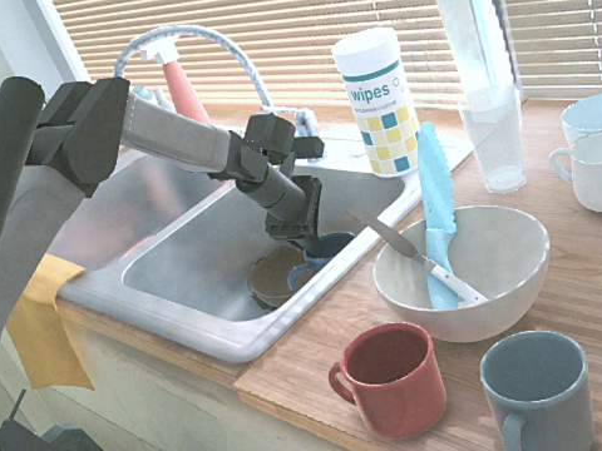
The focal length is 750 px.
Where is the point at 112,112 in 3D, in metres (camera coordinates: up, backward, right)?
(0.121, -0.812, -0.202)

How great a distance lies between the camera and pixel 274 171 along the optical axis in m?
1.059

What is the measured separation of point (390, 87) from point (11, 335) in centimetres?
80.8

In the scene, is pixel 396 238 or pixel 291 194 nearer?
pixel 396 238

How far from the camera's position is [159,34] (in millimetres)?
1278

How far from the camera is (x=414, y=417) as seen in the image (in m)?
0.710

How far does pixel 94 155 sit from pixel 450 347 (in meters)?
0.434

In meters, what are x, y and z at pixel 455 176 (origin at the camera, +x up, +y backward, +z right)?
(0.076, -1.139, 0.238)

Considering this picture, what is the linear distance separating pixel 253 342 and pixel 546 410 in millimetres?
414

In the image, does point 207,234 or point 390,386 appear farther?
point 207,234

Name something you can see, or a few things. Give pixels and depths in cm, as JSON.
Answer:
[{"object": "clear drinking glass", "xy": [497, 143], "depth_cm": 100.3}, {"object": "yellow cloth", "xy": [36, 320], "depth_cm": 122.6}, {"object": "red mug", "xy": [381, 360], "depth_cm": 78.0}, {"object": "red spray bottle", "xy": [178, 83], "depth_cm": 149.3}, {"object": "white container", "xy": [393, 150], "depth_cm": 115.5}, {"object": "light blue utensil", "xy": [433, 188], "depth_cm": 90.5}]

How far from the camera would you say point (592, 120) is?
107.6 centimetres

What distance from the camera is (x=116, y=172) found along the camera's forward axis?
1625 mm

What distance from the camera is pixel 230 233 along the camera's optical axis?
1.360 metres

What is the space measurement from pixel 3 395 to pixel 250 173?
41.13 inches

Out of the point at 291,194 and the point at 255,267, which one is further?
the point at 255,267

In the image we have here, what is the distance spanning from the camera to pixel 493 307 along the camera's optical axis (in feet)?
2.397

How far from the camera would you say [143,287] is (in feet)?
4.082
